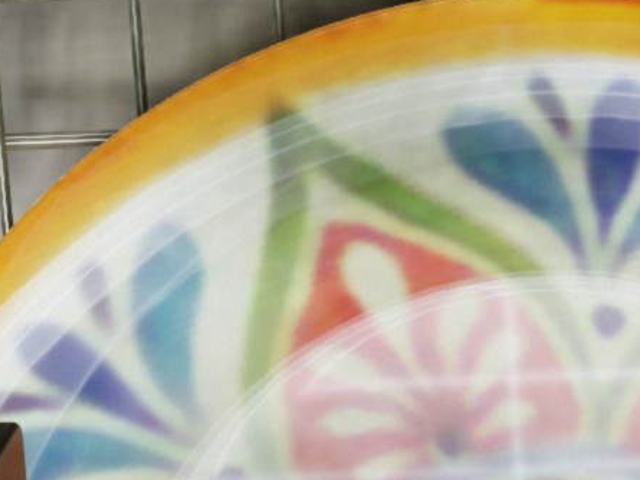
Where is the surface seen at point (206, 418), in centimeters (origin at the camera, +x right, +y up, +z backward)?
(-2.1, -3.3, -30.7)

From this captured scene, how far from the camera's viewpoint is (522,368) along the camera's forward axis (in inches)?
11.83

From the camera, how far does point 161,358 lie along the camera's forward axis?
302 mm

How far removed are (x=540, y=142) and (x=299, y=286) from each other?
5.0 centimetres

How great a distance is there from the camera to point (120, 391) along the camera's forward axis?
303 mm

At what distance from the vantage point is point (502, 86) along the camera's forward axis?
0.285 metres

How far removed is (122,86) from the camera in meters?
0.339

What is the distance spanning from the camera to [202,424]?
307mm

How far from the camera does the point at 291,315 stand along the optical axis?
0.301m

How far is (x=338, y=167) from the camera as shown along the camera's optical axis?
0.291 metres

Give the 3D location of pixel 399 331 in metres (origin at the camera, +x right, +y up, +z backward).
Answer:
(0.014, -0.016, -0.302)

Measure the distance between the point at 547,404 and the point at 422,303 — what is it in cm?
2.9

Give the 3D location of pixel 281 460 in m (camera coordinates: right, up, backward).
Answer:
(-0.007, -0.040, -0.308)

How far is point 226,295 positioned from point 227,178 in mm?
21

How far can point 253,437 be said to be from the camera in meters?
0.307
